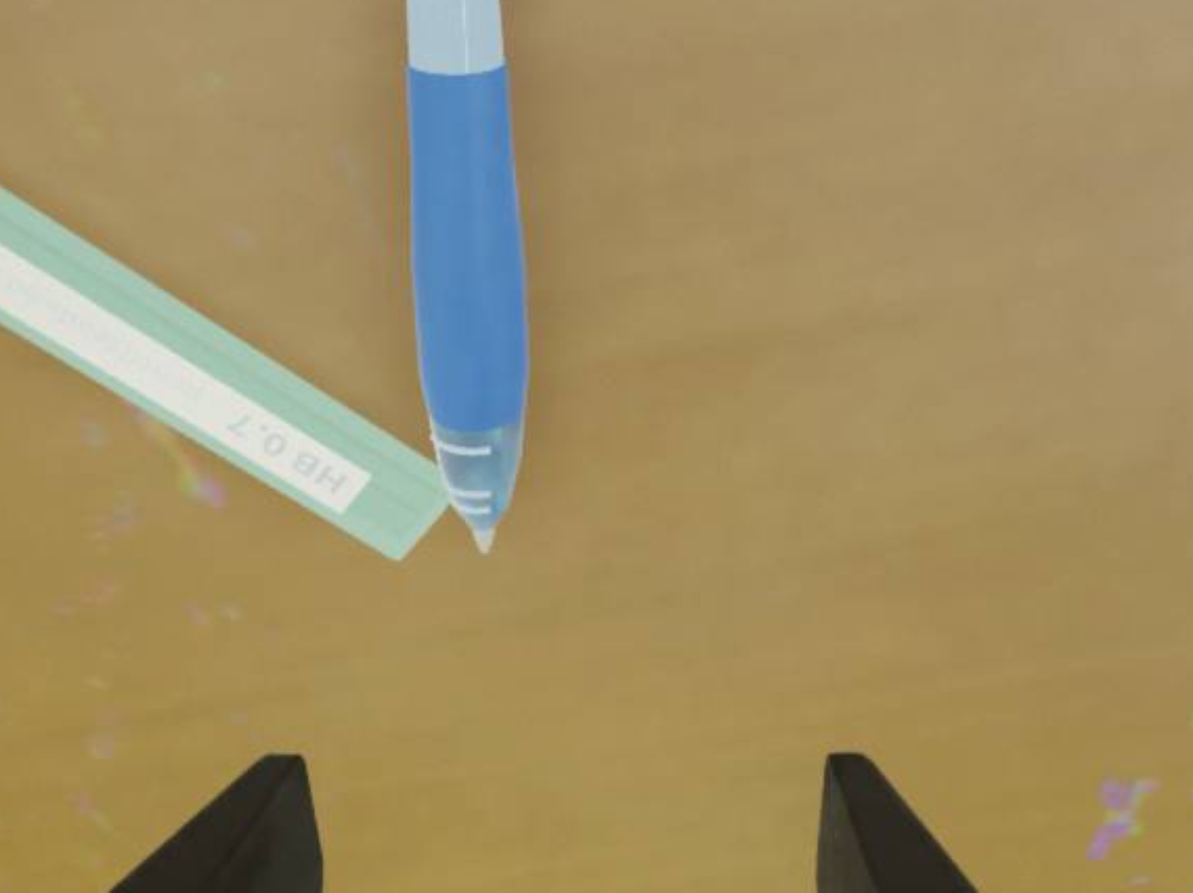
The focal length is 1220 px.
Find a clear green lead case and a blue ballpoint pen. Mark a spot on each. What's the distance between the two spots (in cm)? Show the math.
Clear green lead case: pixel (212, 409), depth ~ 13.0 cm
Blue ballpoint pen: pixel (468, 126), depth ~ 11.2 cm
Gap in the image plane ~ 4.0 cm
Depth gap = 13.0 - 11.2 = 1.8 cm
Total distance = sqrt(gap in the image plane**2 + depth gap**2) = sqrt(4.0**2 + 1.8**2) = 4.4 cm
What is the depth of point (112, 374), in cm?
12.8
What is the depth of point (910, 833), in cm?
8.1
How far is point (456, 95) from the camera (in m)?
0.111
